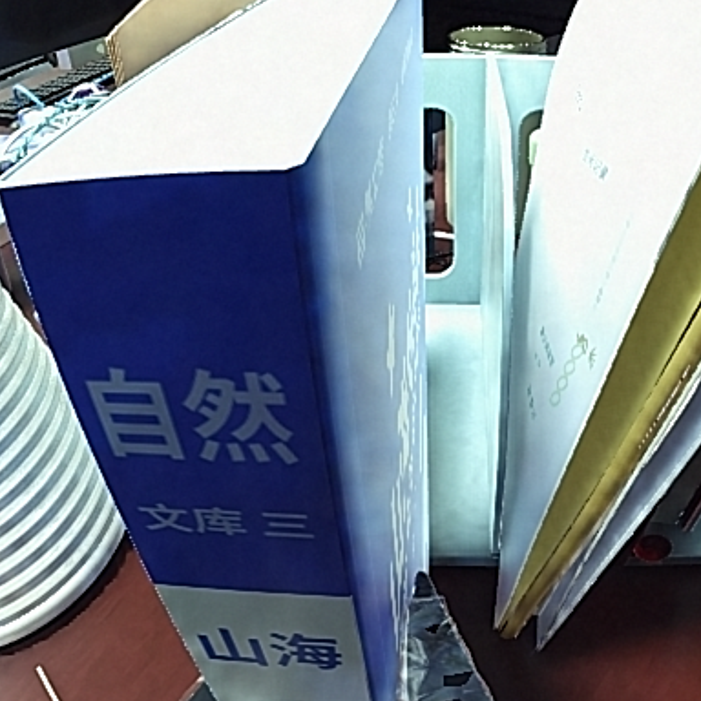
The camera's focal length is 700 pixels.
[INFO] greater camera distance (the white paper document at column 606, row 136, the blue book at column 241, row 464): The white paper document.
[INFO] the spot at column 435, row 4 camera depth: 47.8 cm.
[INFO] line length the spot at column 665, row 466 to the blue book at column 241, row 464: 17.9 cm.
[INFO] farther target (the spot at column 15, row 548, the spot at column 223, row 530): The spot at column 15, row 548.
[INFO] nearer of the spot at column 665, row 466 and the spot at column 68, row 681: The spot at column 665, row 466.
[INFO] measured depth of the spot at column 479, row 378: 39.3 cm.
